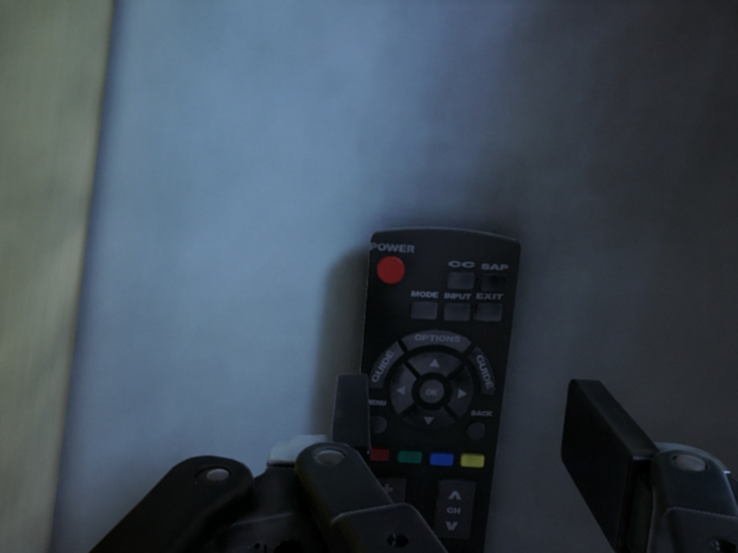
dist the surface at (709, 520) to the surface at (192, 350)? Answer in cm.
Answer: I get 18.4 cm.
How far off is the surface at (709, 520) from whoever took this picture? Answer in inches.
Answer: That's 3.8 in.
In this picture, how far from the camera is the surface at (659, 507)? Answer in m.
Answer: It's 0.109 m away.
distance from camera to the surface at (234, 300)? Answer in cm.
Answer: 24.1 cm or so.
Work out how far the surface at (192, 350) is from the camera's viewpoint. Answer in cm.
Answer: About 24.6 cm from the camera.
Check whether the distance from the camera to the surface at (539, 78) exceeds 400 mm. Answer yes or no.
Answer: no
